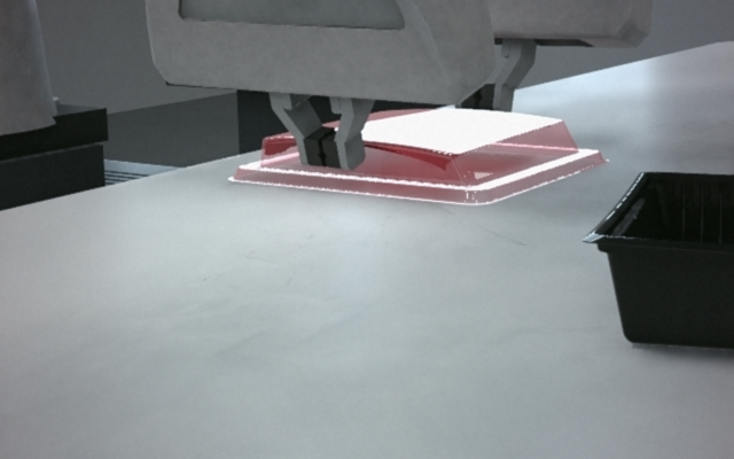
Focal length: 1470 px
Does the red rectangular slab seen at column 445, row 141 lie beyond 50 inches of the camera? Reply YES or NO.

NO

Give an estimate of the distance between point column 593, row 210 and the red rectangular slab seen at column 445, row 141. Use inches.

Measured in 3D, the distance from point column 593, row 210 to the red rectangular slab seen at column 445, row 141 is 4.1 inches.

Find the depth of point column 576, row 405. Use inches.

Looking through the camera, point column 576, row 405 is about 17.6 inches away.

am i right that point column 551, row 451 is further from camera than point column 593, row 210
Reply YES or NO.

NO

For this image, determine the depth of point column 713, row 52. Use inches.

Point column 713, row 52 lies at roughly 60.2 inches from the camera.

